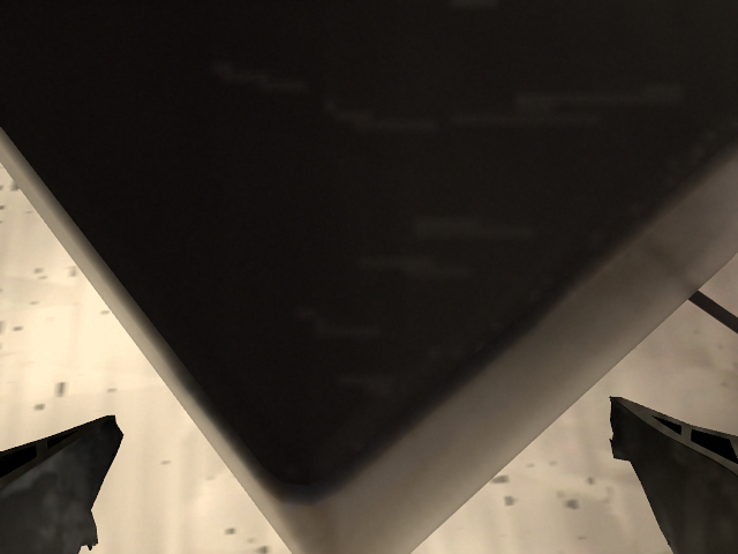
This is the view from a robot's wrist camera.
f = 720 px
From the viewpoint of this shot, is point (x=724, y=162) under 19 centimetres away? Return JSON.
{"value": true}
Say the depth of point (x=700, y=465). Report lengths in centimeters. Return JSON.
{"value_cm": 8.9}
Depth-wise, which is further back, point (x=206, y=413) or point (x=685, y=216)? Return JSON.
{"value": "point (x=685, y=216)"}
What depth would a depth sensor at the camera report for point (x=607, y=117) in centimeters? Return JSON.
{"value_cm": 9.8}
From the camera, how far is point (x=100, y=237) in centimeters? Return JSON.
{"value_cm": 9.0}
